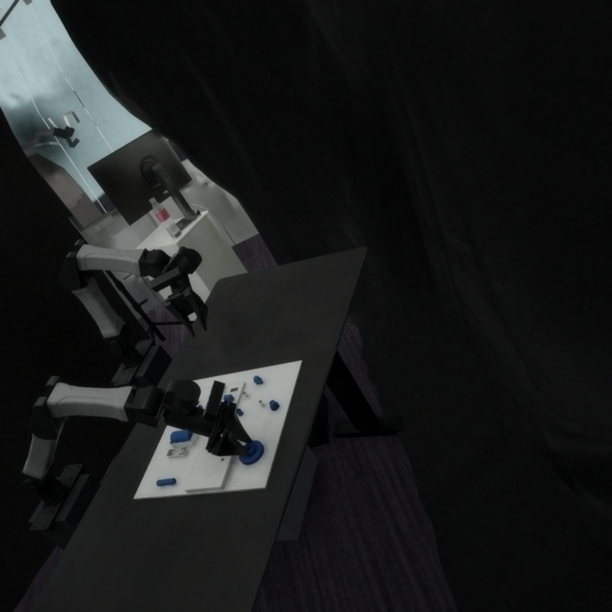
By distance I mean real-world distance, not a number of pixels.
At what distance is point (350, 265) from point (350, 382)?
50.9cm

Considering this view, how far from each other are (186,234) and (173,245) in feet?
0.30

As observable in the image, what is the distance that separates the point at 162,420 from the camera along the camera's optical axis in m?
1.70

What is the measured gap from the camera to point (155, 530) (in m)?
1.40

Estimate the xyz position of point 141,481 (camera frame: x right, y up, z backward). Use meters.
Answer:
(-0.414, -0.443, -1.539)

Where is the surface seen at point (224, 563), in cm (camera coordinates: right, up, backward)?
(-16.6, -52.4, -124.2)

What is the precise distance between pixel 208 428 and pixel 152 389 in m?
0.15

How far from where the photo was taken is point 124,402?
4.351 ft

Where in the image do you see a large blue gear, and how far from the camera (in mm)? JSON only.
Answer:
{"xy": [254, 450], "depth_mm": 1413}

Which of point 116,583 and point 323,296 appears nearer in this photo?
point 116,583

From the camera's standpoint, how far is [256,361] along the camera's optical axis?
1711mm

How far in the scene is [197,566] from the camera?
1.27 m

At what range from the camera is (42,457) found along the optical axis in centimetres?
149.6

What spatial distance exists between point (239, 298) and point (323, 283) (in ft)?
1.04

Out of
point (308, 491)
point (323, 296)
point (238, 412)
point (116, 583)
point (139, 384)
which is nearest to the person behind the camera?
point (116, 583)

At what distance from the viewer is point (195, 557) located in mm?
1287

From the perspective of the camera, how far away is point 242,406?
1581mm

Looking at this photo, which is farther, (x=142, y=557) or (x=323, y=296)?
(x=323, y=296)
